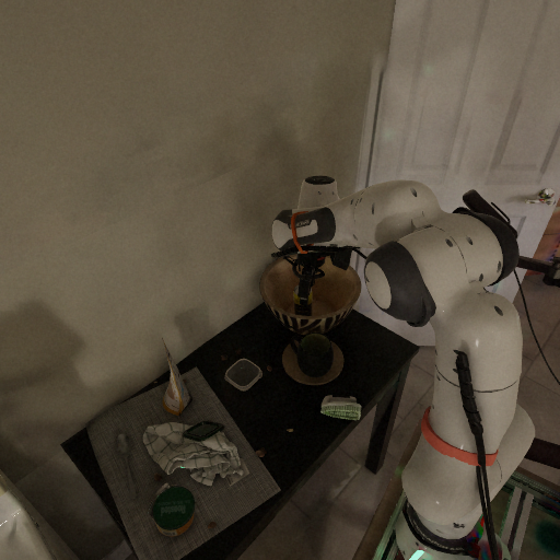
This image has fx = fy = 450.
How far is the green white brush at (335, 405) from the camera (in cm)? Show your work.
Physical size ≈ 10.3 cm
Endpoints: (321, 404), (360, 409)
Size in the image = √((360 − 321)² + (409 − 404)²) = 39 px
Distance = focal length × physical size ÷ size in the image = 450 × 10.3 ÷ 39 = 118.8 cm
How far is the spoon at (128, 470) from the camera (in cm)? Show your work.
Physical size ≈ 16.8 cm
Endpoints: (121, 434), (134, 498)
Size in the image = √((134 − 121)² + (498 − 434)²) = 65 px
Distance = focal length × physical size ÷ size in the image = 450 × 16.8 ÷ 65 = 116.3 cm
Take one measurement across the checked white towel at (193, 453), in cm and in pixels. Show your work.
Physical size ≈ 25.1 cm
Endpoints: (145, 444), (240, 463)
Size in the image = √((240 − 145)² + (463 − 444)²) = 97 px
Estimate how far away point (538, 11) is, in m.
1.339
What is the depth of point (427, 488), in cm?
64.5
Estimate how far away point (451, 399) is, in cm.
61.5
